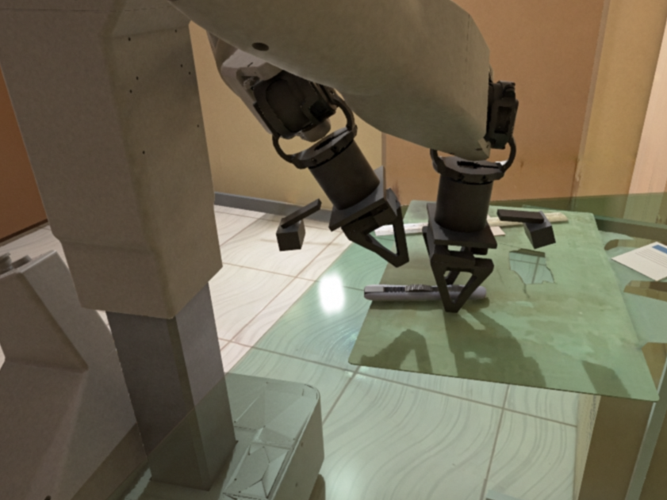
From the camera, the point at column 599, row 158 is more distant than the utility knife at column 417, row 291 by 134.0 cm.
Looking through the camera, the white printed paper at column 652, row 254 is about 70.2 cm away.
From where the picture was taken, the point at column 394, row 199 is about 58.5 cm away.
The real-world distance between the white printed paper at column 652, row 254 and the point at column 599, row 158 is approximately 143.7 cm.
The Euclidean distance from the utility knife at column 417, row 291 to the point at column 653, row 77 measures 167.2 cm.
